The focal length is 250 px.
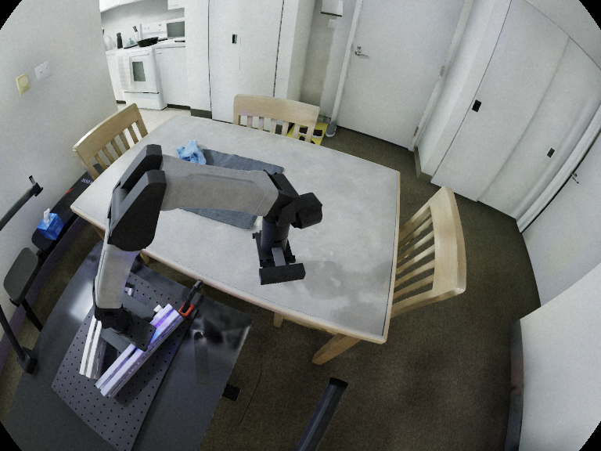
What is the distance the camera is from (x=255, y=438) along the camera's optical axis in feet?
2.88

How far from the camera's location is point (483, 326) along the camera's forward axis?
1.37 meters

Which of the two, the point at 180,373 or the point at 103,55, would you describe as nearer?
the point at 180,373

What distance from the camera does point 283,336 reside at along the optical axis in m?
1.25

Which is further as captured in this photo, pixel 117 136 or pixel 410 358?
pixel 117 136

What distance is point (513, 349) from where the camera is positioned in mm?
1208

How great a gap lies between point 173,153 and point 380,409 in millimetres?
1627

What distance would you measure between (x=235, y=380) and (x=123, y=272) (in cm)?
101.8

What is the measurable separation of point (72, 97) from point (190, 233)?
1516mm

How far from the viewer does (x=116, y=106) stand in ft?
4.65

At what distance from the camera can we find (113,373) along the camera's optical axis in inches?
15.34

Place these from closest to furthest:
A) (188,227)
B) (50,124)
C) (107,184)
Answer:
(188,227) < (107,184) < (50,124)

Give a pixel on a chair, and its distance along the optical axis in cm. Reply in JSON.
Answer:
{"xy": [241, 104], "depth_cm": 108.9}

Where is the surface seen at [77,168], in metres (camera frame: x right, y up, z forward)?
(-1.644, 0.419, 1.266)

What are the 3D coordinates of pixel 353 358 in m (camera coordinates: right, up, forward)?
(0.291, -0.735, 1.205)

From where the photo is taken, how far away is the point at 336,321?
1.936ft

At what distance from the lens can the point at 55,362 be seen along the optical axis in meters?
0.38

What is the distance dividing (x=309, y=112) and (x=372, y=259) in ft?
2.43
